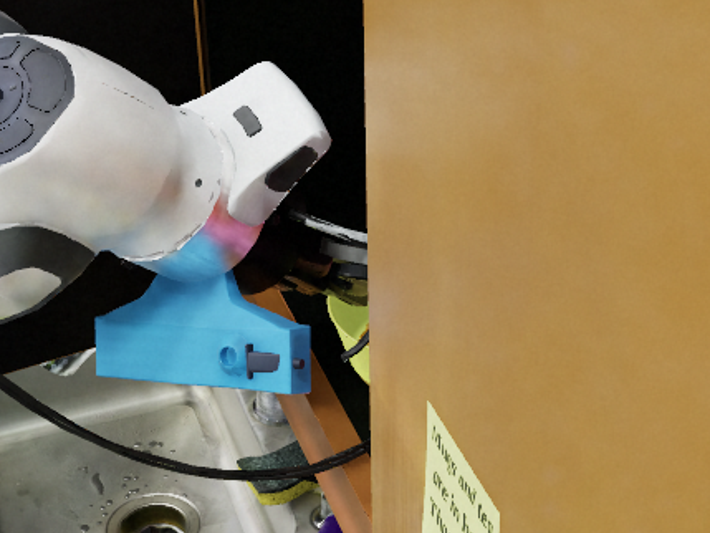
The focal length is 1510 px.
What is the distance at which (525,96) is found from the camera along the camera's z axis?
0.479m

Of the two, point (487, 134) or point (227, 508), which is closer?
point (487, 134)

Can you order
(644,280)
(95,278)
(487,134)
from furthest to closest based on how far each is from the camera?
(95,278) > (487,134) > (644,280)

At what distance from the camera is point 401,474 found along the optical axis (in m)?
0.710

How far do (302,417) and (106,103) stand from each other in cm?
33.6

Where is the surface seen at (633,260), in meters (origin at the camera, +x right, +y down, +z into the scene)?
(0.079, -0.002, 0.430)

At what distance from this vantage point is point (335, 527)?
158.6 centimetres

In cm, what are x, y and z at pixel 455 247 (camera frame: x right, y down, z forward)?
(3.8, -0.7, 57.1)

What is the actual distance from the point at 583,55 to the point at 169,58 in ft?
2.010

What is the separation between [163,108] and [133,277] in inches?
13.66

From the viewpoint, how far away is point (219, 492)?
1901mm

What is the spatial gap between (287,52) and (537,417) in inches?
22.88

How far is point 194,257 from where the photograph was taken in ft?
2.633

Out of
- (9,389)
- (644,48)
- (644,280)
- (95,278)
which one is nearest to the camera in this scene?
(644,48)

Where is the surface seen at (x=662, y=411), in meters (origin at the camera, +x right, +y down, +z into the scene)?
(0.088, 0.041, 0.431)

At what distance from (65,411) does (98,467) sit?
113 millimetres

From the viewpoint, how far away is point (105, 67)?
0.729 metres

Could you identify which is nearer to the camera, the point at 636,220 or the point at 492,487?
the point at 636,220

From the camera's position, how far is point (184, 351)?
2.717 ft

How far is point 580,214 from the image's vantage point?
458 millimetres

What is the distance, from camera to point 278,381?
2.617 feet

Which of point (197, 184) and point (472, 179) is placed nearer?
point (472, 179)

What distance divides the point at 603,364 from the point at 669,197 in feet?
0.261
